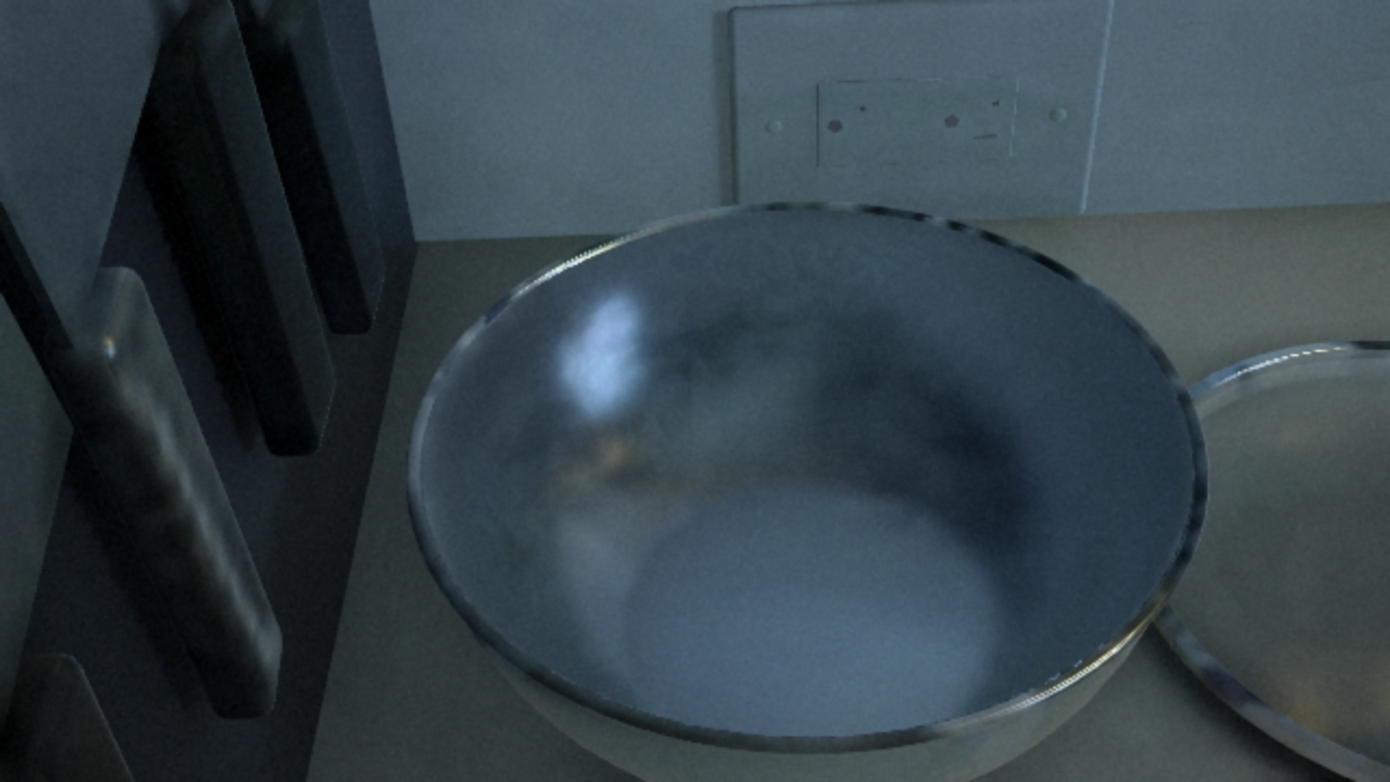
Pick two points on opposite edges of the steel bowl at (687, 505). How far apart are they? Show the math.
Actual span ~ 19.5 cm
Edge pixels: (406, 492), (1209, 492)
Apparent span = 1209 - 406 = 803 px
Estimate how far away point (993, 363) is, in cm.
46.9
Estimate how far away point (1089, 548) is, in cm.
43.3
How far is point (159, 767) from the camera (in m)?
0.312
